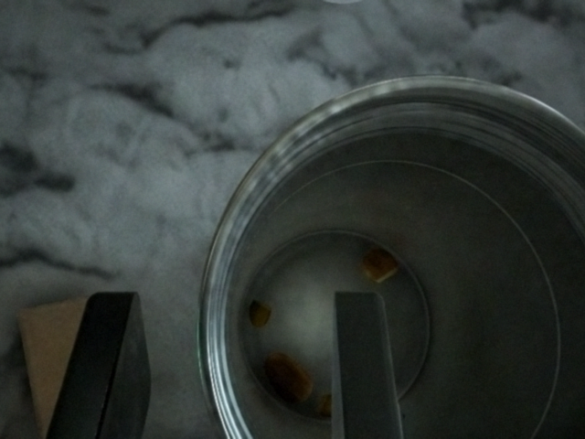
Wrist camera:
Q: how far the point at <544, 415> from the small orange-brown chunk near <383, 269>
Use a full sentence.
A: The direct distance between the point at <544, 415> and the small orange-brown chunk near <383, 269> works out to 8.5 cm.
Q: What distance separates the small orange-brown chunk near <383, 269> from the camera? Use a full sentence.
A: The range from the camera to the small orange-brown chunk near <383, 269> is 26.8 cm.
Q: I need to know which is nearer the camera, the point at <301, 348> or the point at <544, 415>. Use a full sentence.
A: In this photo, of the point at <301, 348> and the point at <544, 415>, the one closer to the camera is the point at <544, 415>.
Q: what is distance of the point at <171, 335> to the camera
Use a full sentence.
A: From the viewpoint of this photo, the point at <171, 335> is 26.6 cm away.
